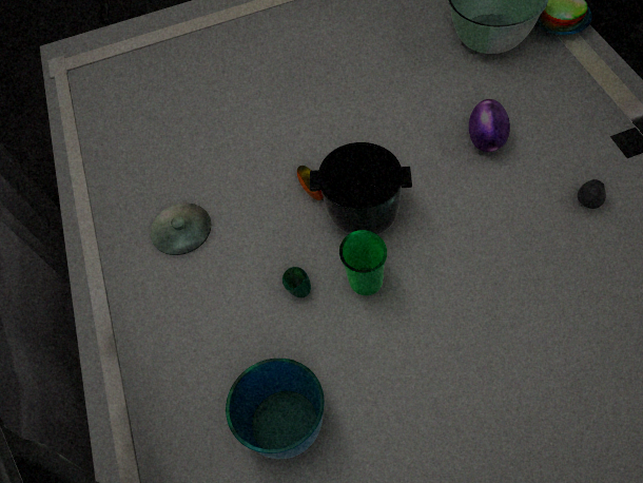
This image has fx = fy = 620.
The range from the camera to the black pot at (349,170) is 91.5 centimeters.
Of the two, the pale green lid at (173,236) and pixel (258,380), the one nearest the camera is pixel (258,380).
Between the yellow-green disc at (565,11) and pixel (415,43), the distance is 25.1 centimeters.
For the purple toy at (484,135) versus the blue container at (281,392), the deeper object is the purple toy.
